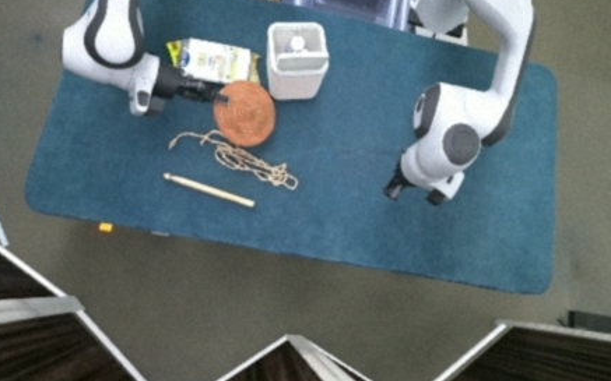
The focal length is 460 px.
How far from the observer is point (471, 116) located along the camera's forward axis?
2.685 ft

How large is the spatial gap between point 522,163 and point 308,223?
2.150ft

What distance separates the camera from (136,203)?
1.15 metres

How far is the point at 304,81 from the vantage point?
3.746 ft

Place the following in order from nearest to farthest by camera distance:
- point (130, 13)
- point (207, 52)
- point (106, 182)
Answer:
point (130, 13) < point (106, 182) < point (207, 52)

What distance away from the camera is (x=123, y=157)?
1169 mm

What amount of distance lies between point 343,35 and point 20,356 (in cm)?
117.0

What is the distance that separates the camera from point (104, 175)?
45.40 inches

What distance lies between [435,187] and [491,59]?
68.9 cm

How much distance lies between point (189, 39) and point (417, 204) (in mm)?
760

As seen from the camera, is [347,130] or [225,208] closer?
[225,208]

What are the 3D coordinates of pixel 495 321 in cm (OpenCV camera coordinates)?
(81.2, 56.1, 194.1)

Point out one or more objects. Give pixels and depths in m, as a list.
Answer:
- light wooden stick (250, 204): 1.169 m
- white bin (305, 73): 1.099 m
- orange brown woven round coaster (250, 123): 1.110 m

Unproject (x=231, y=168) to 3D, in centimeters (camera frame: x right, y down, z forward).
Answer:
(-19.2, -5.8, 119.4)

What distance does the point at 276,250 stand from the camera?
1.17 meters

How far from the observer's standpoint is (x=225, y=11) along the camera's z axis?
4.228 feet

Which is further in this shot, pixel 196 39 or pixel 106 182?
pixel 196 39

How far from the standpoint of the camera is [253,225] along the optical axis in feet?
3.86
